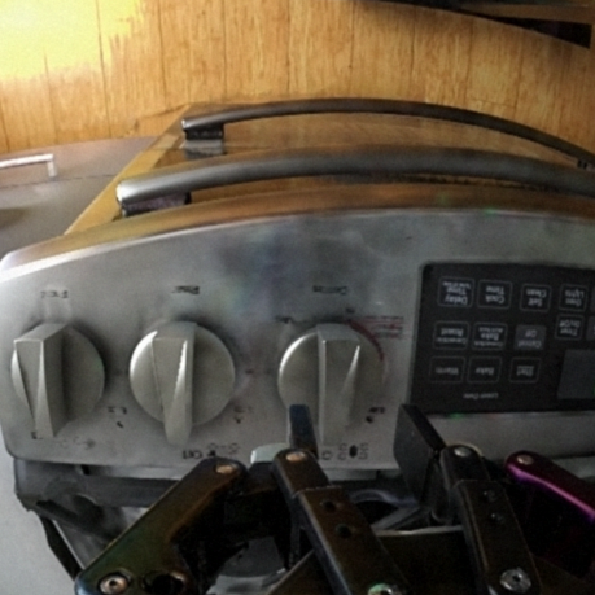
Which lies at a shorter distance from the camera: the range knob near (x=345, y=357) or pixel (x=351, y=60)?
the range knob near (x=345, y=357)
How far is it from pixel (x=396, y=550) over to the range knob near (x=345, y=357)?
11.6 cm
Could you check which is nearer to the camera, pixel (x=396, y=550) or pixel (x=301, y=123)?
pixel (x=396, y=550)
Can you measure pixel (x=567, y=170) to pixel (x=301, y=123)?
49.2 cm
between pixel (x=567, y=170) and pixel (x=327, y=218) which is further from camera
pixel (x=567, y=170)
